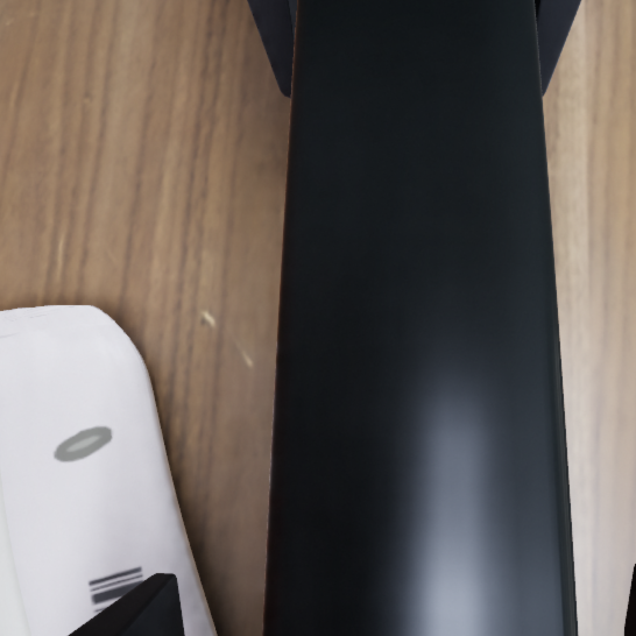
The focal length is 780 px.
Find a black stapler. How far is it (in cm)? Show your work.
Position in the image: (375, 375)
Edges: (278, 311), (563, 324)
Apparent size = √((563 - 278)² + (324 - 311)²) = 285 px
Real size ≈ 2.9 cm
Depth = focal length · real size / apparent size = 780 · 2.9 / 285 = 7.9 cm
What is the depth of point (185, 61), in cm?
26.3
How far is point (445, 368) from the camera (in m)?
0.076
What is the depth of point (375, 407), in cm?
7.4
